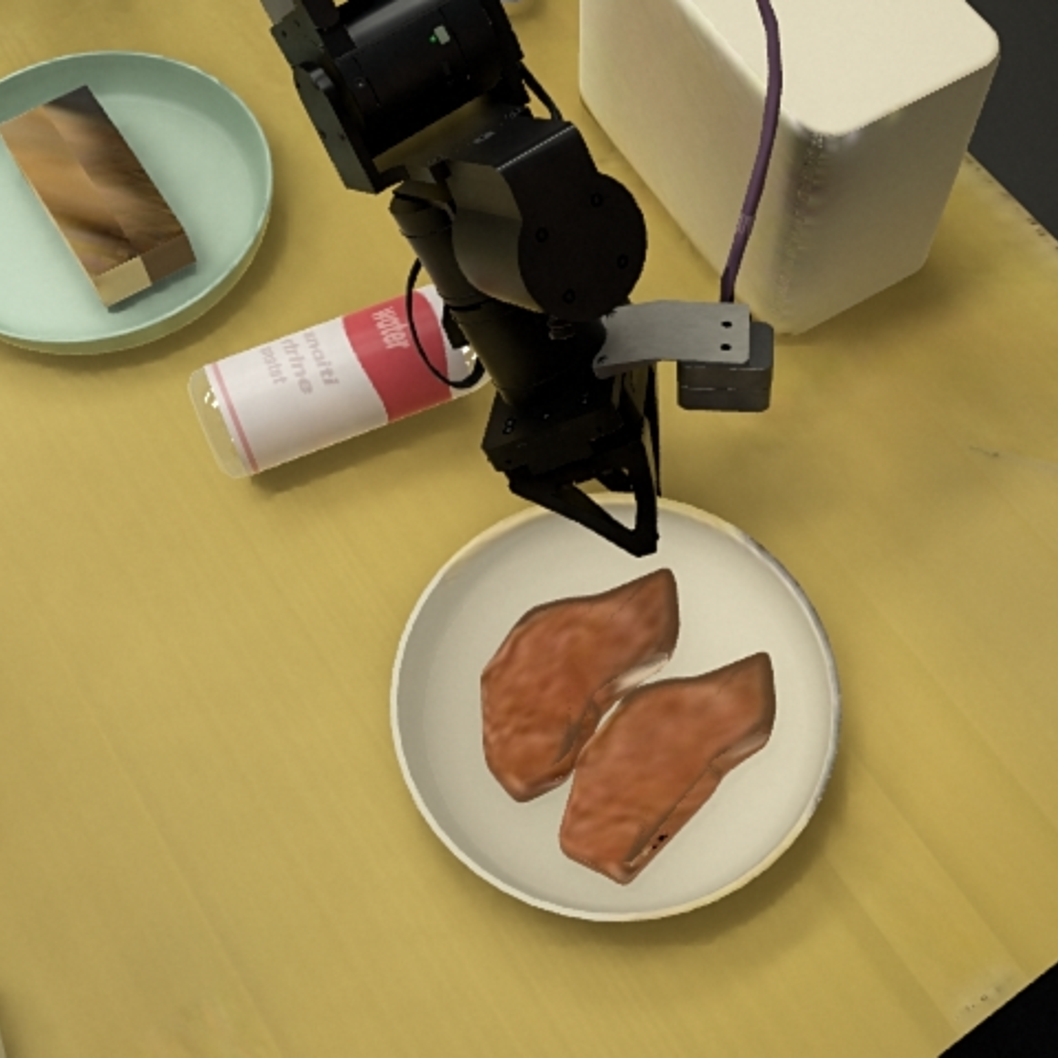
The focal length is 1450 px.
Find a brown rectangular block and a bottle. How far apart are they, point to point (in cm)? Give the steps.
Brown rectangular block: pixel (54, 168), depth: about 80.3 cm
Bottle: pixel (287, 402), depth: about 71.9 cm
Gap in the image plane: about 19.9 cm
Depth gap = 80.3 - 71.9 = 8.4 cm
Straight-line distance = sqrt(gap in the image plane^2 + depth gap^2) = sqrt(19.9^2 + 8.4^2) = 21.6 cm
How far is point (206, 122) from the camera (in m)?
0.861
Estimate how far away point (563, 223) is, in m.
0.541
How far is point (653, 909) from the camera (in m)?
0.643
